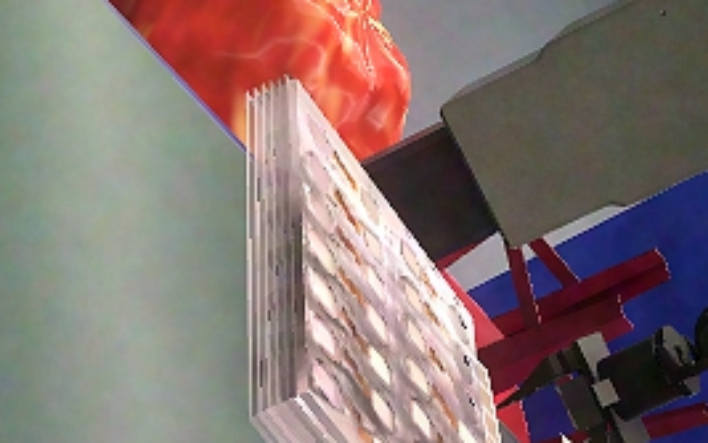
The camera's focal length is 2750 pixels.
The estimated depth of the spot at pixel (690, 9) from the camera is 2.7 metres.
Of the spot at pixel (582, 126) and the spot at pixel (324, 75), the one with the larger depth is the spot at pixel (324, 75).
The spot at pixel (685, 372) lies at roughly 2.3 metres from the camera.
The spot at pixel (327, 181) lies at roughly 2.3 metres from the camera.
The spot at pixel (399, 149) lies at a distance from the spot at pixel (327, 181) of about 0.5 metres.
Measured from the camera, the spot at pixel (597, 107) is 2.8 metres away.
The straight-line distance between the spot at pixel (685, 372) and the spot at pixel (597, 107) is 0.6 metres.
